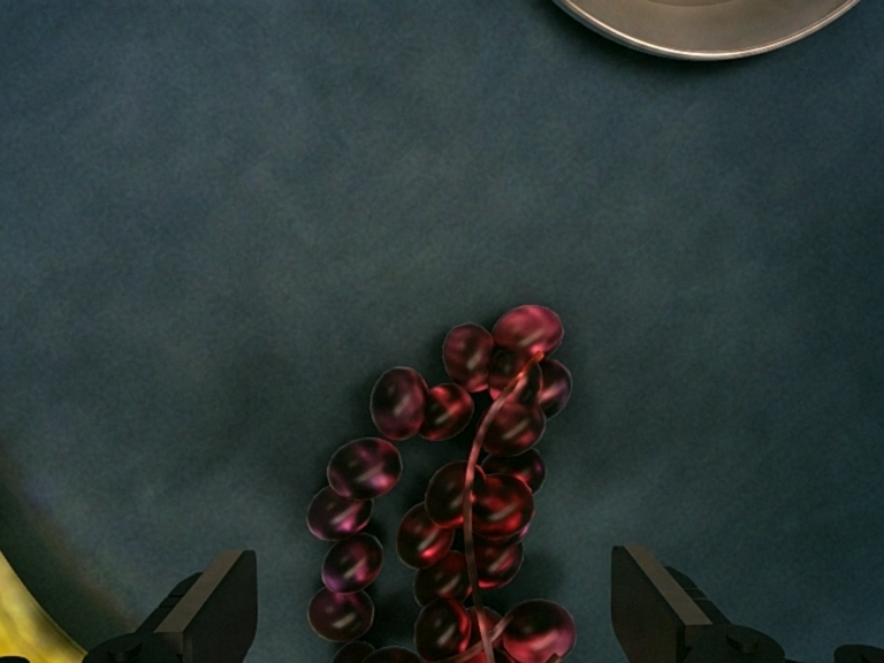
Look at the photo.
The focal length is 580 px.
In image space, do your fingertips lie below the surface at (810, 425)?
yes
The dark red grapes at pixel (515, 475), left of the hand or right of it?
right
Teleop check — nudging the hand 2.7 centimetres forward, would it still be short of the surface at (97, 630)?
yes
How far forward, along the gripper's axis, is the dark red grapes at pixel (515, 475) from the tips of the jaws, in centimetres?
~2.3 centimetres
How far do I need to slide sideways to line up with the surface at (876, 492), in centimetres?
14.4 centimetres to the right
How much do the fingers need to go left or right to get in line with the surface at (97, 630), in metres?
0.108 metres to the left
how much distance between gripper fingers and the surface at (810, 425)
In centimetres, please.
~13.1 centimetres
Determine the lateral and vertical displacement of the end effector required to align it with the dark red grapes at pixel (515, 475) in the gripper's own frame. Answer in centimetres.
2.3 centimetres to the right; 1.8 centimetres up
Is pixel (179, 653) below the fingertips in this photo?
yes
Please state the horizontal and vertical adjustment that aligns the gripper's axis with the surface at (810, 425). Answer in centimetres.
12.1 centimetres to the right; 2.9 centimetres up
